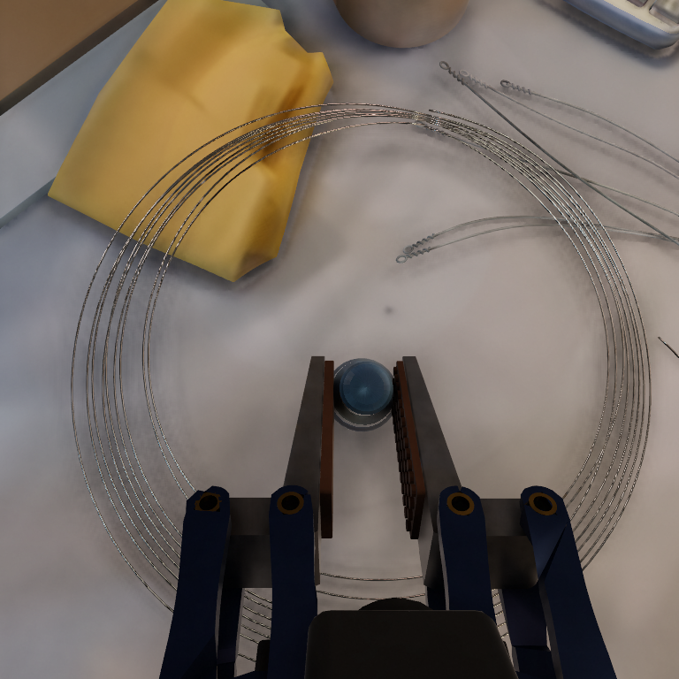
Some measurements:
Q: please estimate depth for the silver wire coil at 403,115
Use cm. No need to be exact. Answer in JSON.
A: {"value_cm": 20}
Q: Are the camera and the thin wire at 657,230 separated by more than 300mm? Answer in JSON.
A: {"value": false}
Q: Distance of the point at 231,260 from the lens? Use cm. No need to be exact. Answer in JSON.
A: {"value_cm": 19}
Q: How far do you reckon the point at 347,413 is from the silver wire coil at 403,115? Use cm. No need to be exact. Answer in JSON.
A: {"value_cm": 12}
